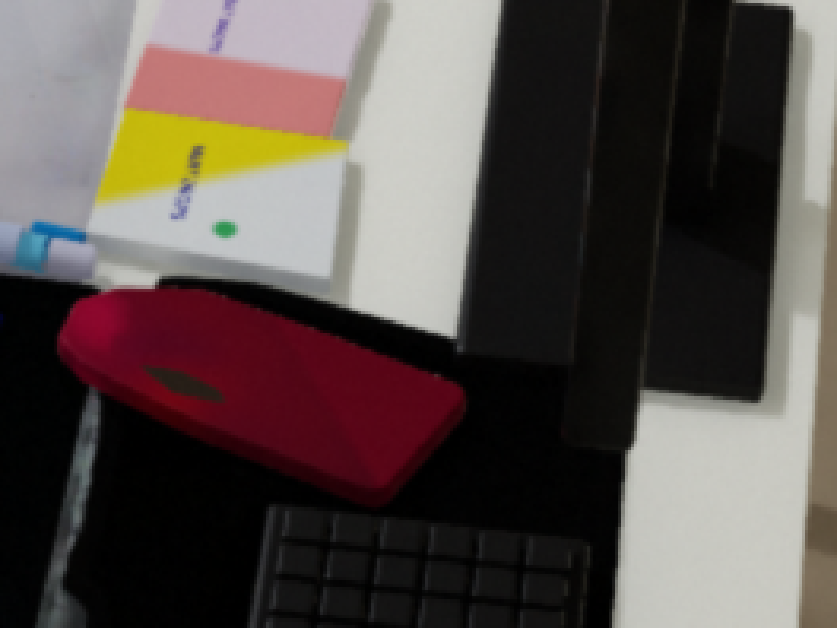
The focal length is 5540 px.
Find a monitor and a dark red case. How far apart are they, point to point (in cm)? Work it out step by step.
Monitor: at (603, 169), depth ≈ 200.0 cm
Dark red case: at (245, 366), depth ≈ 228.7 cm
Difference in the image plane ≈ 15.3 cm
Depth difference = 228.7 − 200.0 = 28.7 cm
Total distance = √(difference in the image plane² + depth difference²) = √(15.3² + 28.7²) = 32.5 cm
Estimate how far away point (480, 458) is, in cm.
226.9
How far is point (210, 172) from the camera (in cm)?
238.0
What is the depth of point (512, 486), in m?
2.257
